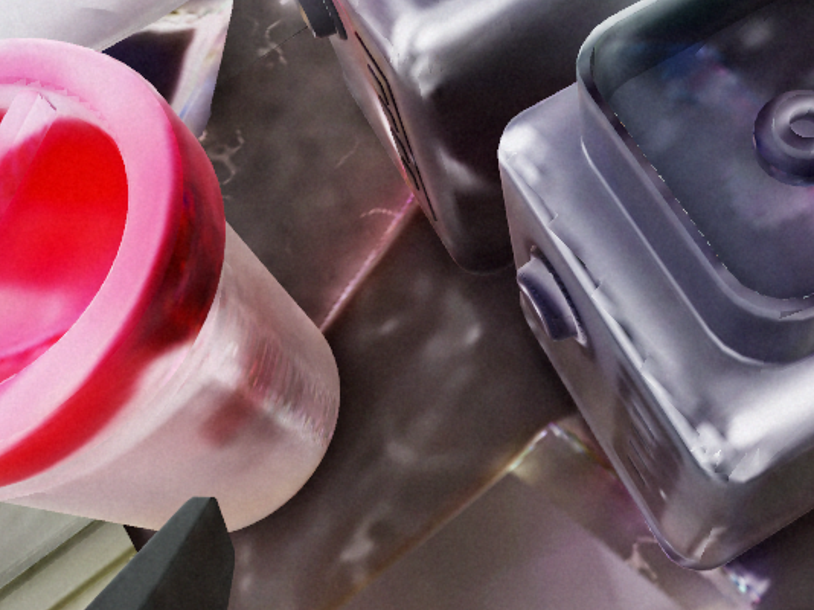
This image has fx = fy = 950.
1. how much left or right till im lined up with the black machine near column 706, row 317
Roughly 49 millimeters right for the black machine near column 706, row 317.
2. How far should you strafe to line up with the spot at column 799, row 464?
Estimate: 88 millimeters right.
3. Figure out the distance from the fingertips to the spot at column 96, row 394.
About 235 millimeters straight-line.
4. How far must you still advance to be level with the black machine near column 706, row 317?
Close to 150 millimeters.
